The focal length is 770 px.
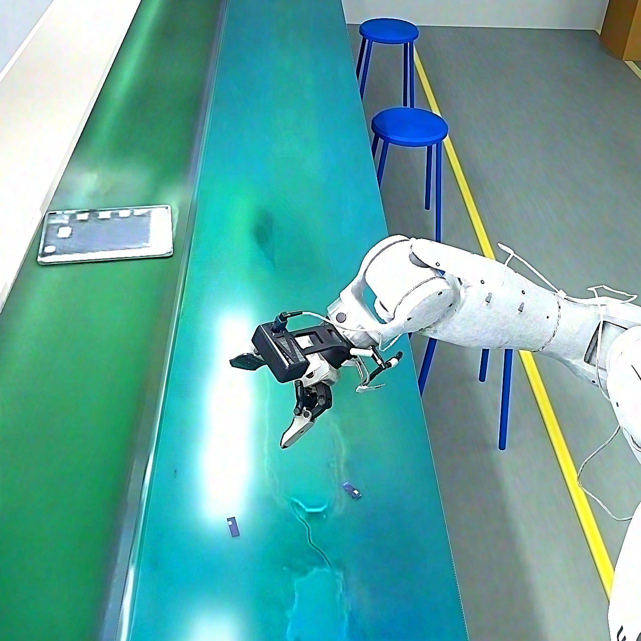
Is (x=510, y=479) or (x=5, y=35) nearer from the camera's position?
(x=5, y=35)

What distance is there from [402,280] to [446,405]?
1651mm

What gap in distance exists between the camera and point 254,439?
128.5 cm

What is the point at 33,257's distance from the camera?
5.642 ft

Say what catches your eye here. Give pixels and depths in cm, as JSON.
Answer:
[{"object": "grey board", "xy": [68, 235], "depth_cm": 178.2}]

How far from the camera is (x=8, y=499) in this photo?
1.21 m

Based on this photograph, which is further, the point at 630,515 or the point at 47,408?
the point at 630,515

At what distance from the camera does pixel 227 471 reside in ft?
4.04

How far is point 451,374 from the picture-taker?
102.09 inches

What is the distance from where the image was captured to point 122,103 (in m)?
2.36

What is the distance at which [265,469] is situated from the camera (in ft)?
4.06

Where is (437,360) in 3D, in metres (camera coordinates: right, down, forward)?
(0.402, 0.138, 2.646)

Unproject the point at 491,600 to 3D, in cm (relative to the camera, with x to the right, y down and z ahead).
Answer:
(43.1, 70.6, 194.8)

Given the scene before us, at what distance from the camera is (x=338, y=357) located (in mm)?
926

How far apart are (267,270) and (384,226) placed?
0.33 meters

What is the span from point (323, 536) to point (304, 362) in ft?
1.35

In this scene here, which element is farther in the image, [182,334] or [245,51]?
[245,51]

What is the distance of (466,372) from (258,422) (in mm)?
1420
